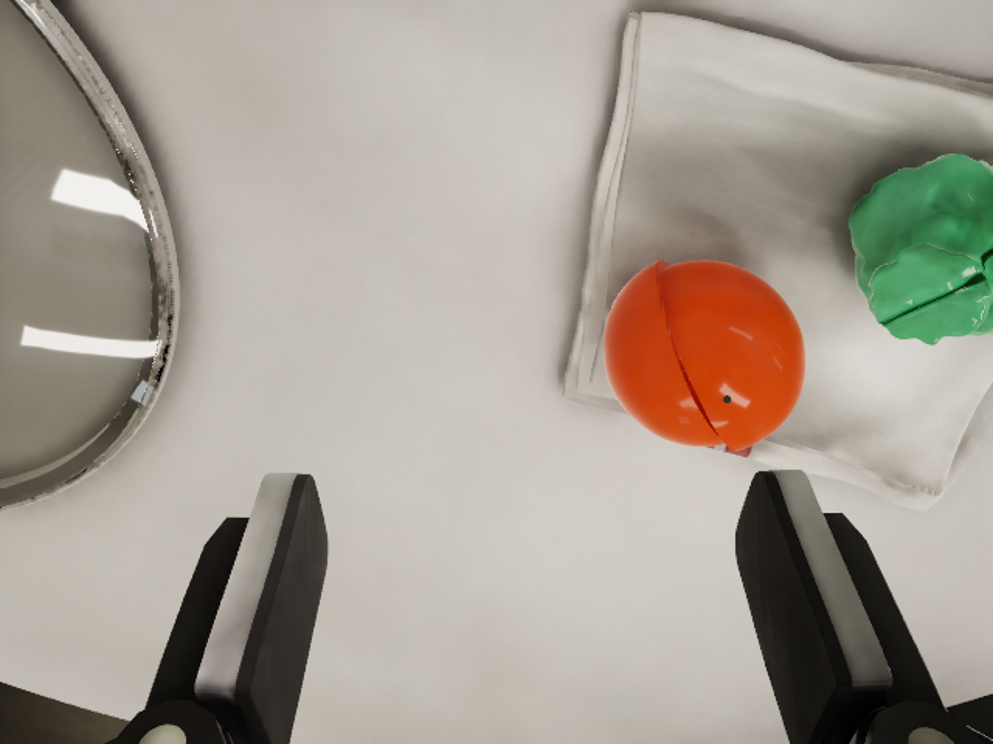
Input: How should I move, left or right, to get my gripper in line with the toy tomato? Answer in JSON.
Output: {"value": "right"}
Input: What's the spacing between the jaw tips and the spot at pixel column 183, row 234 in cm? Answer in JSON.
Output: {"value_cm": 17.9}
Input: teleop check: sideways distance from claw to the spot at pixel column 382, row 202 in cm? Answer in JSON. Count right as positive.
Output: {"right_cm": -4.3}
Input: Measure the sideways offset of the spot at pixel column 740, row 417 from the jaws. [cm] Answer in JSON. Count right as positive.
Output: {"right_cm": 6.3}
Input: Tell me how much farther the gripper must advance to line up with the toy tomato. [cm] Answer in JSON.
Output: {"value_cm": 7.4}
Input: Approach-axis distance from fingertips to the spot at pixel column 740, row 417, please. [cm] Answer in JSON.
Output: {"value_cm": 6.9}
